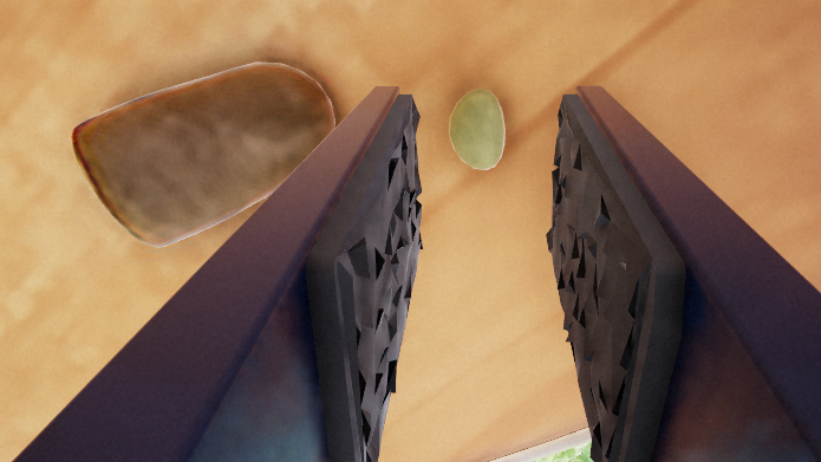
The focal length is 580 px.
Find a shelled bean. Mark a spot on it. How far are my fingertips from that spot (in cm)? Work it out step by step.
Where the fingertips would meet: pixel (486, 175), depth: about 8.8 cm
Shelled bean: pixel (474, 124), depth: about 9.6 cm
Ahead = object depth - fingertip depth = 9.6 - 8.8 = 0.8 cm
Right of the fingertips: about -0.2 cm
Down from the fingertips: about -0.9 cm
Total distance = sqrt(ahead^2 + right^2 + down^2) = sqrt(0.8^2 + (-0.2)^2 + (-0.9)^2) = 1.2 cm
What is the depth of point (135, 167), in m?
0.093
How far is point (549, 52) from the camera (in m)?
0.097
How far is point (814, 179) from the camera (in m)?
0.105
